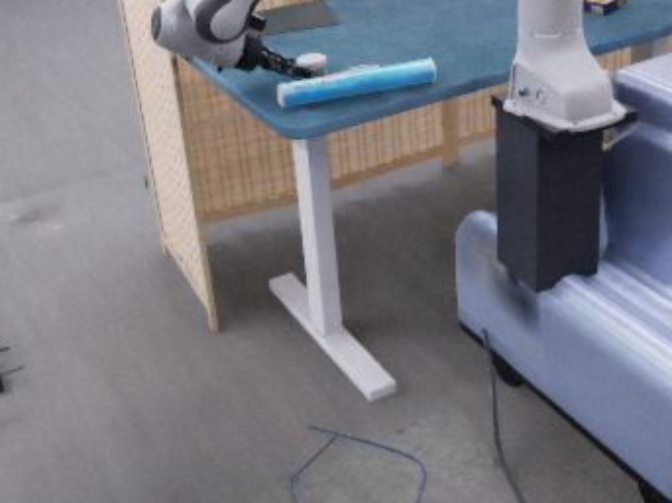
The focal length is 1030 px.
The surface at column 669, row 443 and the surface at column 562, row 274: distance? 36 cm.
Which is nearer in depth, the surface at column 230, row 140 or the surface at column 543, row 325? The surface at column 543, row 325.
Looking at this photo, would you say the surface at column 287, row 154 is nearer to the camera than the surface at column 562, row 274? No.
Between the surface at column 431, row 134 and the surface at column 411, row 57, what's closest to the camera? The surface at column 411, row 57.
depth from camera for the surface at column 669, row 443 182 cm.
